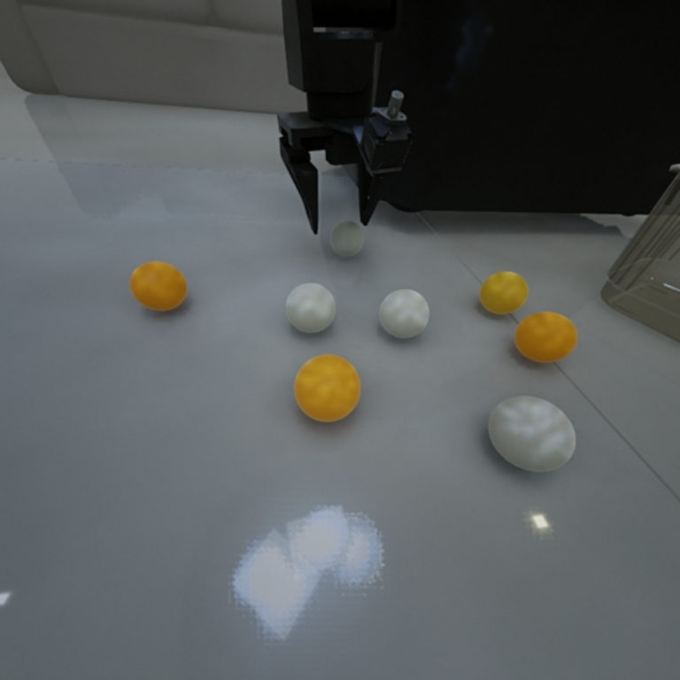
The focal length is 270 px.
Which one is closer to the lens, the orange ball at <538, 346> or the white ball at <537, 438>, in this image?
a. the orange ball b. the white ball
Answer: b
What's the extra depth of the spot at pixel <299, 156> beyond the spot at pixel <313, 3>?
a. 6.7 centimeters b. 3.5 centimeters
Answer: a
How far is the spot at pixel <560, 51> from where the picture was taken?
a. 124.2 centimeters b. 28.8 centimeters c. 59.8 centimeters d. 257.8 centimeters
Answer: b
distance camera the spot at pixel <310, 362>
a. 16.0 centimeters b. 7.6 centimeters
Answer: a
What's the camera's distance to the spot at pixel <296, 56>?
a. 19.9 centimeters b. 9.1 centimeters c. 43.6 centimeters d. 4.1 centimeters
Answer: a
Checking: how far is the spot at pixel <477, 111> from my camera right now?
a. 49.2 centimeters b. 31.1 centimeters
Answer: b
